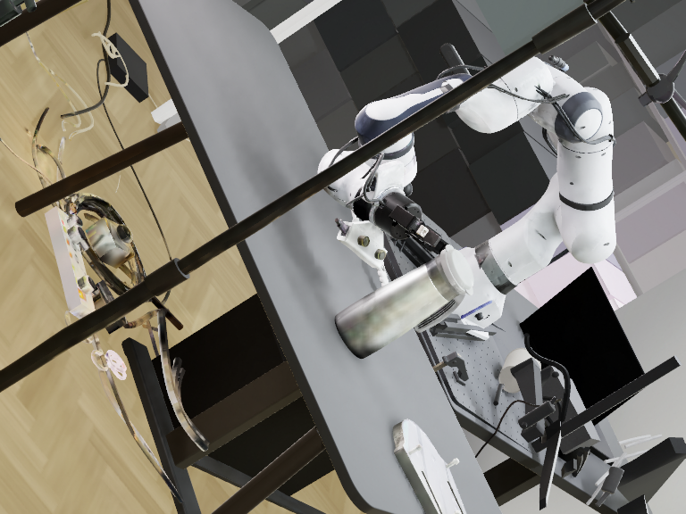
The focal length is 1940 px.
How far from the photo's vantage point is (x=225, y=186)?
3.346 m

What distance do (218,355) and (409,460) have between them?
46.04 inches

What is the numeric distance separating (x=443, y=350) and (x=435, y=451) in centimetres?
51.9

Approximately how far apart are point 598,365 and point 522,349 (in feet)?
0.993

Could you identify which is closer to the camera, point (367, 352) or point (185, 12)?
point (367, 352)

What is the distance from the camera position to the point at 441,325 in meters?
3.938

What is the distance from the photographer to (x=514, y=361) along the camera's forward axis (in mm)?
4226

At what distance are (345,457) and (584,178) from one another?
1041 mm

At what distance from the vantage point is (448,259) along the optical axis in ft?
11.078

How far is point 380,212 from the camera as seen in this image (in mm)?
3488

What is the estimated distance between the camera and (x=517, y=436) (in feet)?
13.511

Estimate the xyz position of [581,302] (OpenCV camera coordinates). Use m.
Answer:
(0.565, 0.109, 4.593)

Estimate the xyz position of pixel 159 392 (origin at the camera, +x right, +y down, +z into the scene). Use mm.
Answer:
(-414, 305, 4384)

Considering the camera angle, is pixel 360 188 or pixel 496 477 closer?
pixel 360 188

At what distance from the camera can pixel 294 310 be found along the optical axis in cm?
329.4

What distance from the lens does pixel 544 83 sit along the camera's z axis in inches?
145.07

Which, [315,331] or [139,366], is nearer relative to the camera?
[315,331]
